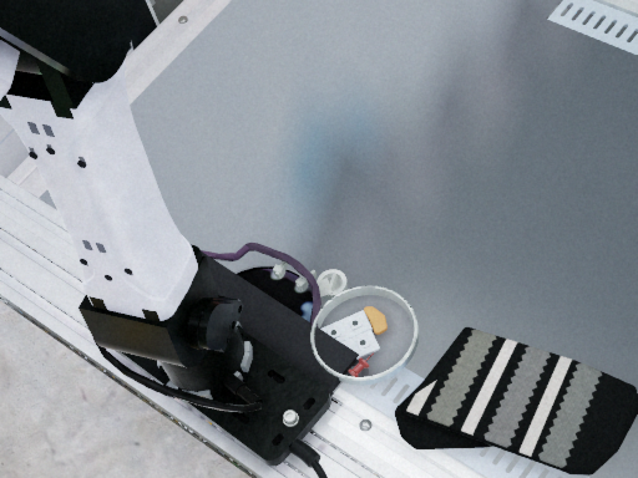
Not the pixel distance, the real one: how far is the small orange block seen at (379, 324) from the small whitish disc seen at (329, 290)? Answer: Approx. 2.0 inches
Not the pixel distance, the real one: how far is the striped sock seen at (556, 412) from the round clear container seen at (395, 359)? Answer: Approx. 5.1 inches
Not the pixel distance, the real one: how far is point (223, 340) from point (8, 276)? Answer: Approx. 11.6 inches
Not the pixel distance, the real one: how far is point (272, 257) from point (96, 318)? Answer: Approx. 8.2 inches
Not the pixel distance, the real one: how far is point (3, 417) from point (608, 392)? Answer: Approx. 18.3 inches
